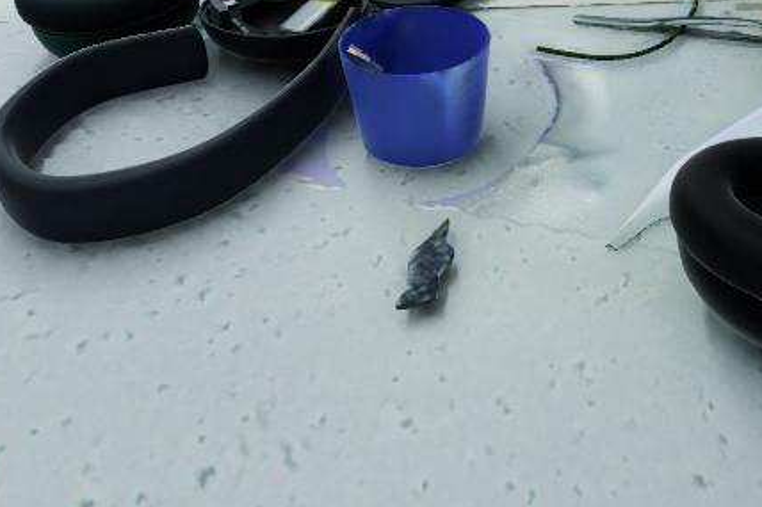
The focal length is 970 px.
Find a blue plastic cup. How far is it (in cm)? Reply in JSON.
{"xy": [413, 52], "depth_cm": 45.3}
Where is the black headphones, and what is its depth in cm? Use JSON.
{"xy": [82, 209], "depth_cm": 37.4}
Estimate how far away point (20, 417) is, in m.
0.318
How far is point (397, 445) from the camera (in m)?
0.301
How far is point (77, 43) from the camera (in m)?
0.487
